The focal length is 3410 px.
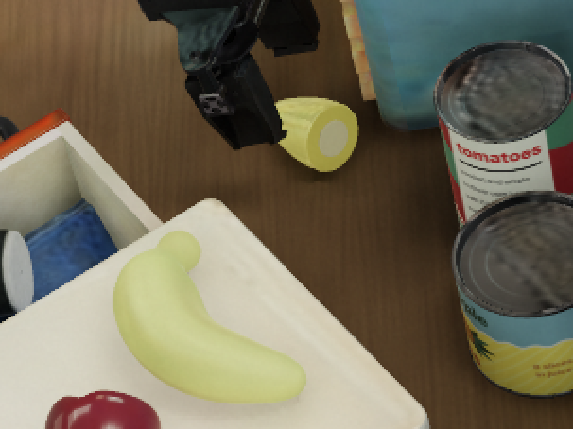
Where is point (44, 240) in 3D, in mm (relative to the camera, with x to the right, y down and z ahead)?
(-101, 11, 1423)

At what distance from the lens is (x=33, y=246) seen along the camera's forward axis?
142.3 centimetres

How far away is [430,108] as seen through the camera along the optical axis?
147.1cm

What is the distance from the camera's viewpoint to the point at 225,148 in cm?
150.5

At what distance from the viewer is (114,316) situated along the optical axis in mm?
1316

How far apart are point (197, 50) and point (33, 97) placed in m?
0.168

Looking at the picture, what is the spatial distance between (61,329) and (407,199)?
0.211 metres

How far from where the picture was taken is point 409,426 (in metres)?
1.257

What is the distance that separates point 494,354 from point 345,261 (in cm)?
10.3

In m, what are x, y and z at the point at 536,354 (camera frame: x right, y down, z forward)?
(0.100, 0.056, 1.362)

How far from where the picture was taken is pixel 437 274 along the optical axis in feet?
4.712

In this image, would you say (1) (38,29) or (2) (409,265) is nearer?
(2) (409,265)

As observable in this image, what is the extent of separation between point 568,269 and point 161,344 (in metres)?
0.188

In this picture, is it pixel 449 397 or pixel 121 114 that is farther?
pixel 121 114

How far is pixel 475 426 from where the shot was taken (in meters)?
1.380

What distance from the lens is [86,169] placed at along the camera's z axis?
140.1 cm
